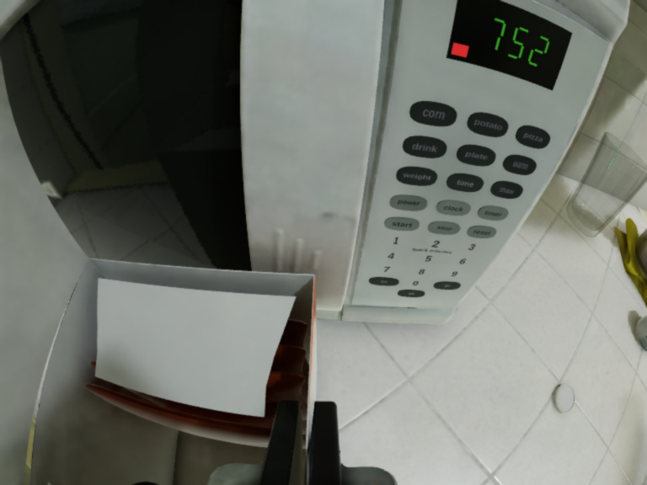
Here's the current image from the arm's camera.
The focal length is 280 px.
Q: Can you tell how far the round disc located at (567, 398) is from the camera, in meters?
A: Roughly 0.156 meters
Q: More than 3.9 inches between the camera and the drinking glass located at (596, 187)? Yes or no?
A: Yes
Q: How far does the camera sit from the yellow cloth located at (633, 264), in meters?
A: Roughly 0.234 meters
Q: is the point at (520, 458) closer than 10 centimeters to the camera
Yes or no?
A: No
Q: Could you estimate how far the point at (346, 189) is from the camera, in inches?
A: Roughly 2.8 inches
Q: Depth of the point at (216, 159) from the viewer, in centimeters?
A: Roughly 9.6 centimeters
